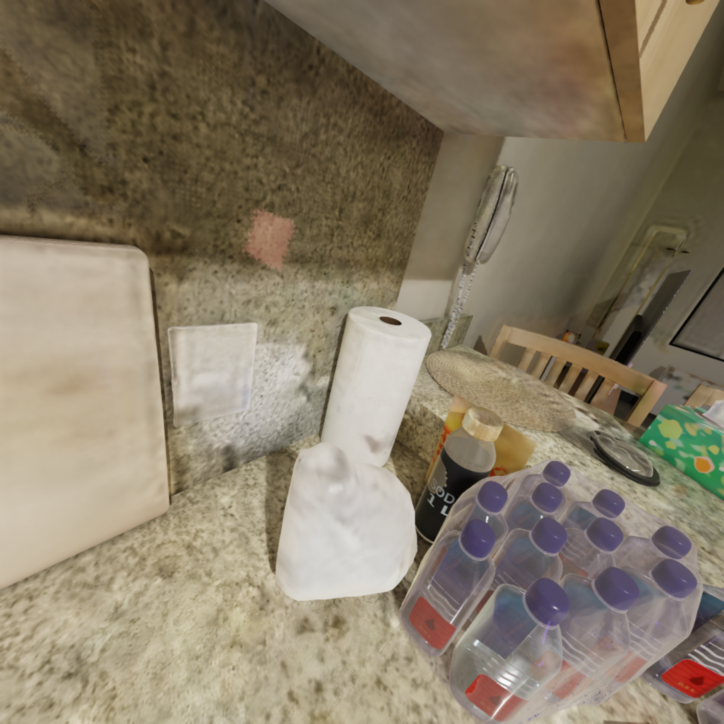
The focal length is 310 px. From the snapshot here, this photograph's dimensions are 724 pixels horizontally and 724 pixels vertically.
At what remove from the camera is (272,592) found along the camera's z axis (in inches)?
15.16

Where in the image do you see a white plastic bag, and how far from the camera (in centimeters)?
(330,544), 28.7 centimeters

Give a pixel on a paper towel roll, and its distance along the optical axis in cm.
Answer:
(369,352), 48.9 cm

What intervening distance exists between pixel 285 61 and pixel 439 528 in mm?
613

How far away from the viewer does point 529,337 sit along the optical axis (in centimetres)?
101.8

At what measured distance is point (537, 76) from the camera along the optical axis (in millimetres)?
296

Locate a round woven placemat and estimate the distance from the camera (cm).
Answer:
[539, 405], 74.5 cm

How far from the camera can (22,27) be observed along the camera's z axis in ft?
0.672

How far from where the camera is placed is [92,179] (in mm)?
259

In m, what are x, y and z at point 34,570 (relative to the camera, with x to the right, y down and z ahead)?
(-0.364, 0.232, 0.345)

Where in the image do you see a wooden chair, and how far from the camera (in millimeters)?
[624, 377], 904 millimeters

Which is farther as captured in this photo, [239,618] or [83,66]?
[239,618]

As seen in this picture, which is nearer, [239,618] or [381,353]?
[239,618]

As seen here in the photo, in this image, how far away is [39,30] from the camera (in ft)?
0.688

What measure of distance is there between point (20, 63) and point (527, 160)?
99.7cm

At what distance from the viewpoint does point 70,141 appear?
241mm

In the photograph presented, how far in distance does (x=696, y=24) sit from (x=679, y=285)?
1542mm

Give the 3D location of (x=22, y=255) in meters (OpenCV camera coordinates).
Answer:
(-0.254, -0.080, 0.233)

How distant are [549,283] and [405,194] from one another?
4.793 ft

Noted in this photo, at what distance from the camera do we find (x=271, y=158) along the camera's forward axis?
0.351 meters
